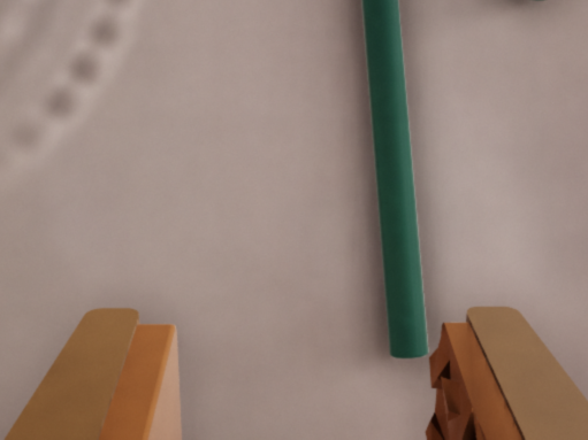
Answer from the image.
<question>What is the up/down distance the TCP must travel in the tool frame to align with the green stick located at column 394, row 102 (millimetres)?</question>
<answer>Shift 13 mm up to line up.</answer>
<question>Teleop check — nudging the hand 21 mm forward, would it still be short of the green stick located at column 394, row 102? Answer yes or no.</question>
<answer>Yes</answer>
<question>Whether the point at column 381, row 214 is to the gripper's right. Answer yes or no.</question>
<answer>Yes</answer>
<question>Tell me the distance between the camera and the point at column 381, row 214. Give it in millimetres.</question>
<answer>Somewhere near 104 mm.</answer>
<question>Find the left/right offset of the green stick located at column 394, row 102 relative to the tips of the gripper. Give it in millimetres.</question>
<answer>13 mm to the right or so.</answer>
